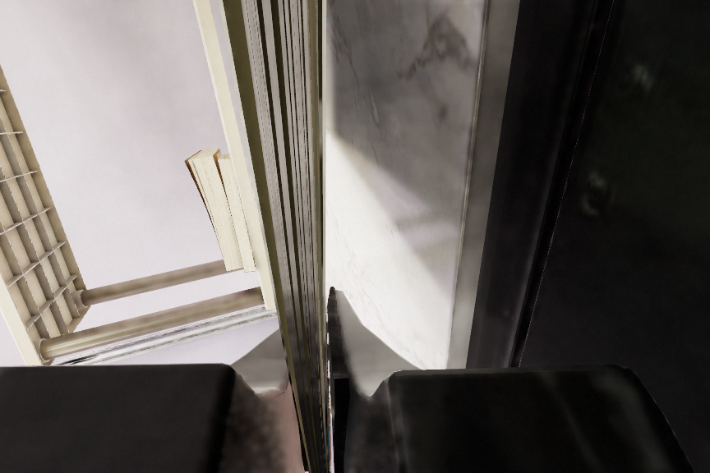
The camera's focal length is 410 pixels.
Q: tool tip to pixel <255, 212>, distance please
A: 15.5 inches
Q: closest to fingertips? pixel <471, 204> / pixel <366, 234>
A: Pixel <471, 204>
